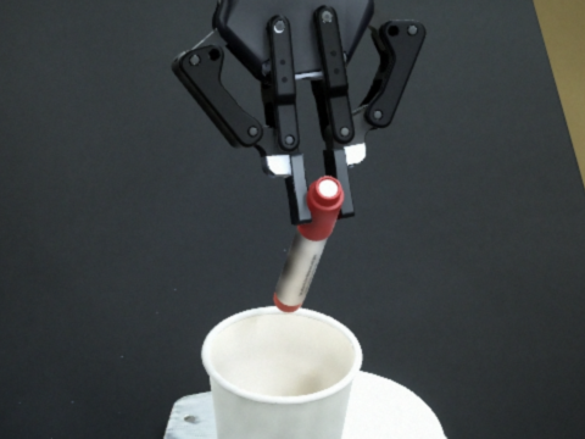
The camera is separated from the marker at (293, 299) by 1.61 meters.
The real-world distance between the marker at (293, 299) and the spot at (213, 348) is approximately 0.07 meters.
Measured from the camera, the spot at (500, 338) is 1.88 meters away.
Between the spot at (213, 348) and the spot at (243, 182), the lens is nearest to the spot at (213, 348).
